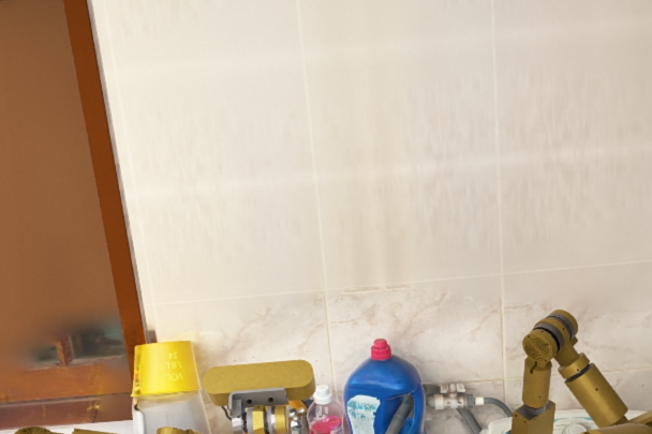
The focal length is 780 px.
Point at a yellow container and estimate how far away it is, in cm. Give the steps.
Location: (160, 368)
Opposite edges: (134, 371), (196, 364)
Apparent span = sqrt((196 - 134)**2 + (371 - 364)**2) = 62 px
Physical span ~ 14.0 cm
Depth = focal length * physical span / apparent span = 780 * 14.0 / 62 = 176.1 cm
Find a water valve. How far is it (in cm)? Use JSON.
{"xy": [450, 403], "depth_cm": 186.7}
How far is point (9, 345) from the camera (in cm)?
190.5
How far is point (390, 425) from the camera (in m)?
1.779
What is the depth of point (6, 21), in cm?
169.4
